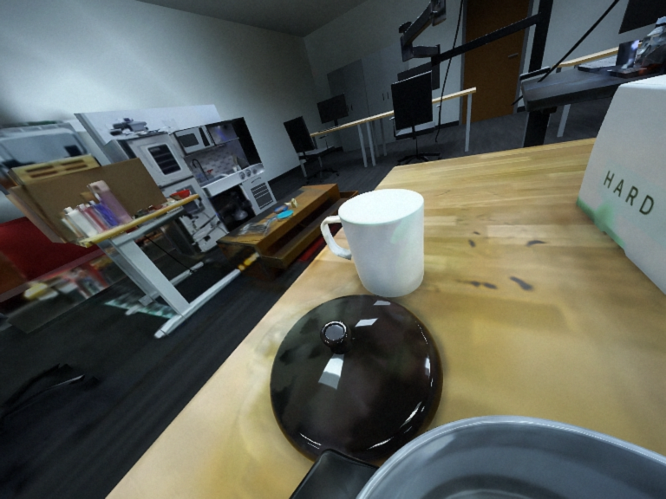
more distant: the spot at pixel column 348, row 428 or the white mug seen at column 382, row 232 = the white mug seen at column 382, row 232
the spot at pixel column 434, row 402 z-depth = 4.8 inches
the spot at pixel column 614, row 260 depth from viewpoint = 6.9 inches
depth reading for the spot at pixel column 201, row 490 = 4.7 inches
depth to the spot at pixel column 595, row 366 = 4.8 inches
